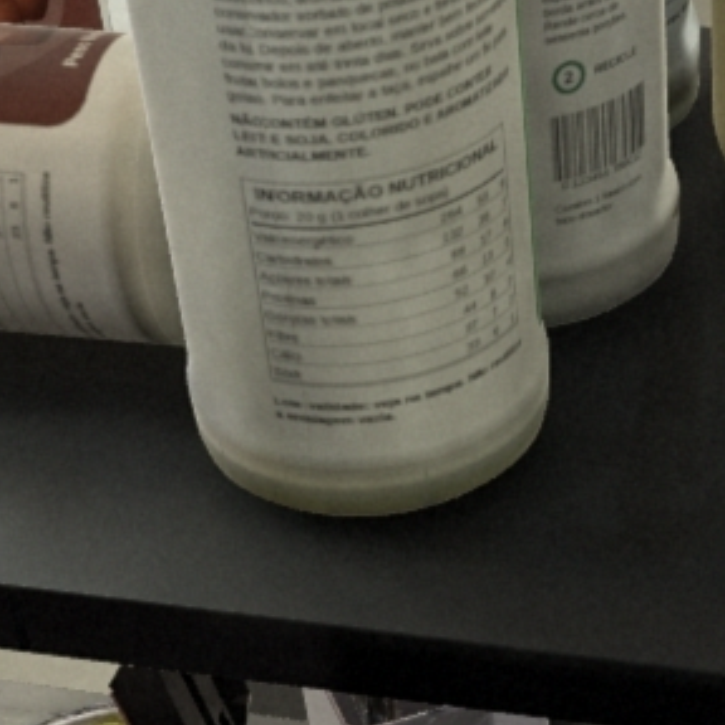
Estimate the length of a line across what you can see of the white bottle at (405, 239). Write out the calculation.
Real size ≈ 7.7 cm
Endpoints: (171, 259), (535, 229)
Size in the image = √((535 − 171)² + (259 − 229)²) = 365 px
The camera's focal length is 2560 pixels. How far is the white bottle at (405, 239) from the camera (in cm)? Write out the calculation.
Depth = focal length × real size / size in the image = 2560 × 7.7 / 365 = 54.0 cm
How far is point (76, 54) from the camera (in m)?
0.582
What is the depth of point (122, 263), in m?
0.578
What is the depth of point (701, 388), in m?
0.597
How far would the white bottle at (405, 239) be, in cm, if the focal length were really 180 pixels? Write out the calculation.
Depth = focal length × real size / size in the image = 180 × 7.7 / 365 = 3.8 cm
